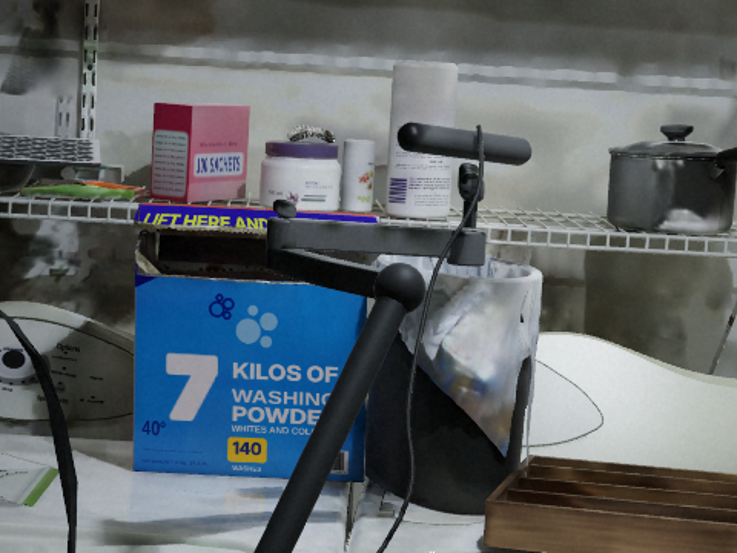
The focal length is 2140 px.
Measured point to point, the surface at (545, 300) and the gray pot at (693, 189) are 0.41 m apart.
Measured from the camera, the gray pot at (693, 189) is 2.77 m away.
The camera is separated from the pink sweetener box at (186, 148) by 2.81 m.
From where the picture was taken, the surface at (137, 458) is about 2.56 m away.
Comparing how far the surface at (561, 483) and the surface at (713, 274) are from the camera, the nearer is the surface at (561, 483).
The surface at (545, 300) has a depth from the camera of 3.11 m.
